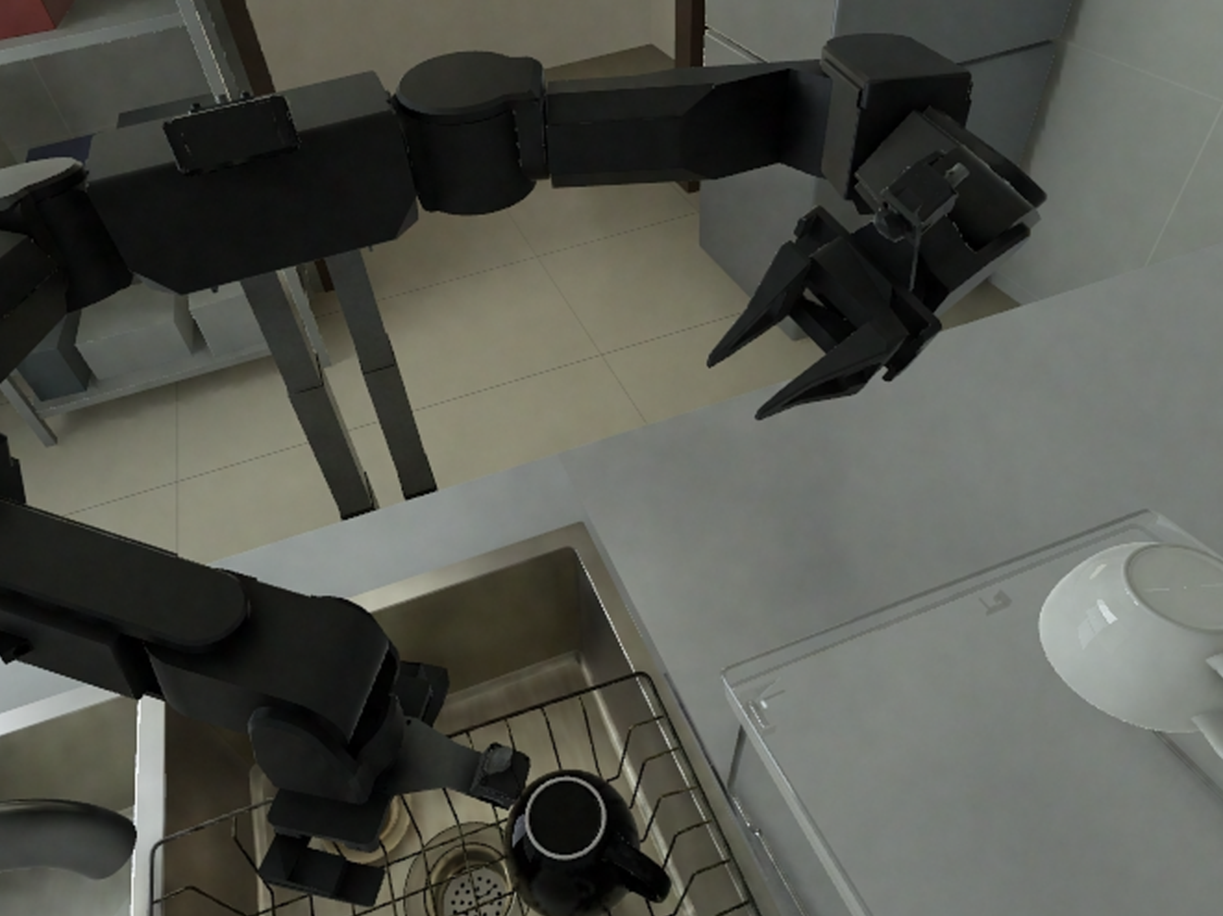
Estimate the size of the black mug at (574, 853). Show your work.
Physical size: about 10.5 cm
Opposite edges: (533, 781), (608, 911)
Apparent size = sqrt((608 - 533)^2 + (911 - 781)^2) = 150 px
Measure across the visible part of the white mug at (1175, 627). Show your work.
Physical size: about 10.0 cm
Opposite edges: (1136, 725), (1206, 551)
Apparent size = sqrt((1206 - 1136)^2 + (725 - 551)^2) = 188 px
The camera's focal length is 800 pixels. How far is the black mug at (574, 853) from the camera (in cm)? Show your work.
Depth = focal length * physical size / apparent size = 800 * 10.5 / 150 = 56.0 cm
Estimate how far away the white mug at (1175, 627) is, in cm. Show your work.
Depth = focal length * physical size / apparent size = 800 * 10.0 / 188 = 42.6 cm
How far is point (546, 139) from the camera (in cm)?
72.3
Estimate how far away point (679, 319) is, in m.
2.381
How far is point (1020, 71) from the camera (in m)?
1.881
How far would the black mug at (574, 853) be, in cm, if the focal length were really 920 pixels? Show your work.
Depth = focal length * physical size / apparent size = 920 * 10.5 / 150 = 64.4 cm
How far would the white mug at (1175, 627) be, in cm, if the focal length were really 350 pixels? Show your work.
Depth = focal length * physical size / apparent size = 350 * 10.0 / 188 = 18.6 cm
